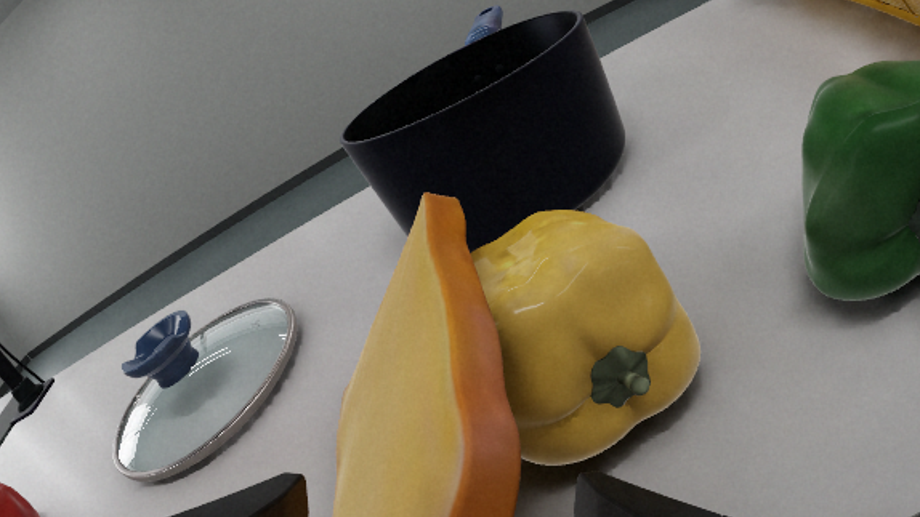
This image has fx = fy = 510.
Question: So is pixel (757, 453) left of the fingers, or right of them? Answer in JSON.
Answer: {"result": "right"}

Question: Pixel (858, 346): lateral and vertical shift needed to align the TCP? Report lengths in m. No need to be exact. Answer in JSON. Use signs: + is right and up.
Answer: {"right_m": 0.13, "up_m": 0.01}

Question: How far in front of the tool tip does the clear glass lid at (153, 445) sit along the approach axis, ignoring sideways offset? Report lengths in m. No need to be exact. Answer in JSON.
Answer: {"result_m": 0.16}

Question: If I'm looking through this camera, how far away is pixel (757, 453)? Report lengths in m. No need to be exact. Answer in JSON.
Answer: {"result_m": 0.11}

